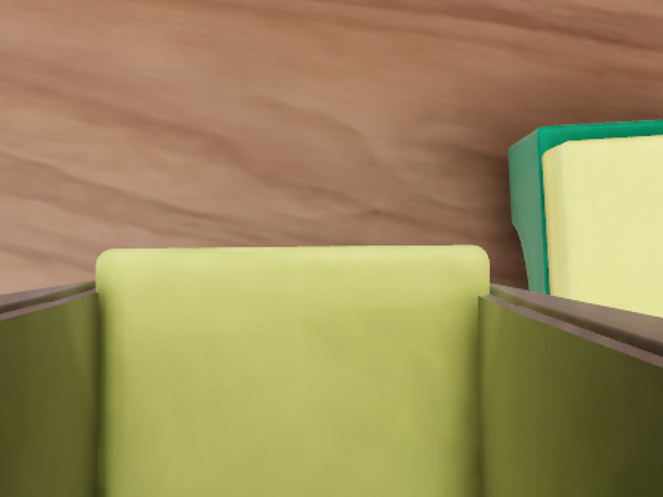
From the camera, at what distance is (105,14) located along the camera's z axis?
0.189 m

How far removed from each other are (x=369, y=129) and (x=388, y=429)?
113 mm

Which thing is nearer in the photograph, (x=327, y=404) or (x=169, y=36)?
(x=327, y=404)

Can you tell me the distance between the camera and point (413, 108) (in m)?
0.189

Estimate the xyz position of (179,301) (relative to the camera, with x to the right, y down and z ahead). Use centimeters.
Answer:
(-1.1, 0.4, 8.1)

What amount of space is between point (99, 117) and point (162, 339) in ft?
0.379

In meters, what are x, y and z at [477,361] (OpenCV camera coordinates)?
(0.011, 0.008, 0.081)

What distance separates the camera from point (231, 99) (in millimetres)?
189

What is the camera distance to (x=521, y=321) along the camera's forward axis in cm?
6.5

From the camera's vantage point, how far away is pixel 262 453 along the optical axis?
80mm

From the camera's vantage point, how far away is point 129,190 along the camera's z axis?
0.620ft

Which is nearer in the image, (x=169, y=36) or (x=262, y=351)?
(x=262, y=351)

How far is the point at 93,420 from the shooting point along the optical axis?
7.9 centimetres

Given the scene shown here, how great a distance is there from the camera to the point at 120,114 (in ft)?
0.620

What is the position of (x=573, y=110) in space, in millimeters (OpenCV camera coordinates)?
(41, -23, 189)

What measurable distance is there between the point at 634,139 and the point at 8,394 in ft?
0.339

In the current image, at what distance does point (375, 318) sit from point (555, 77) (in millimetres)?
119

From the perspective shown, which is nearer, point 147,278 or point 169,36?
point 147,278

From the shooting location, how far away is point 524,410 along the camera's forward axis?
65 millimetres

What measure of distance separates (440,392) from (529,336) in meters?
0.019
